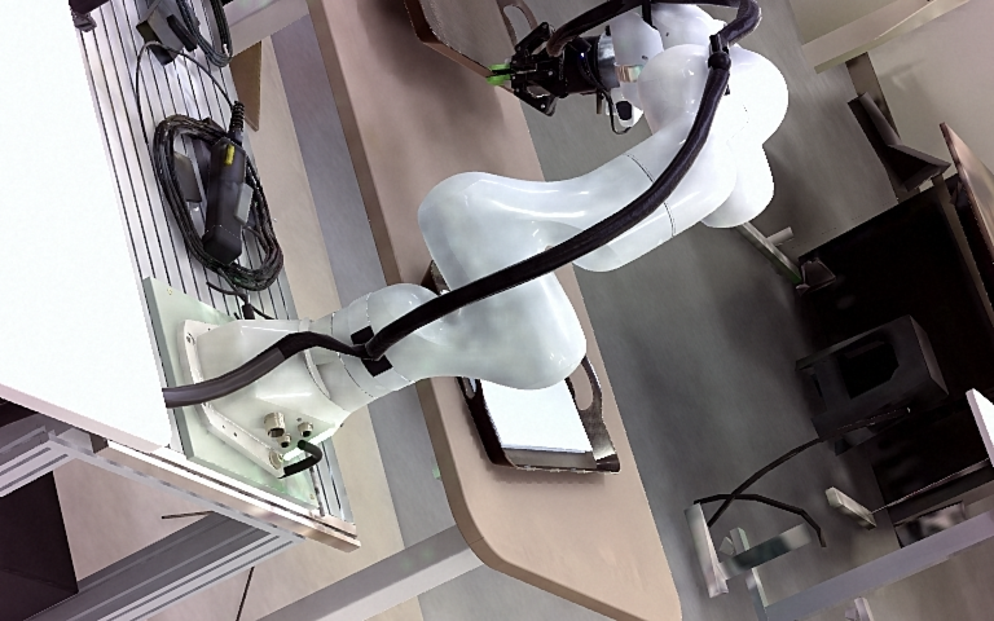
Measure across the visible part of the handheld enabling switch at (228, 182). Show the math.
Physical span: about 4.7 cm
Opposite edges: (208, 180), (247, 184)
Span in pixels = sqrt((247 - 208)^2 + (184 - 180)^2) = 39 px
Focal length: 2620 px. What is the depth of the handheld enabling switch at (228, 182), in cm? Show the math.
Depth = focal length * physical span / span in pixels = 2620 * 4.7 / 39 = 315.7 cm
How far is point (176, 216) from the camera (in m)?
3.066
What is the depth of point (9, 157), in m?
2.604
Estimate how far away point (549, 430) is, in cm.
338.4
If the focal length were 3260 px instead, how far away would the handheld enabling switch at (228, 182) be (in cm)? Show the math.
Depth = focal length * physical span / span in pixels = 3260 * 4.7 / 39 = 392.9 cm
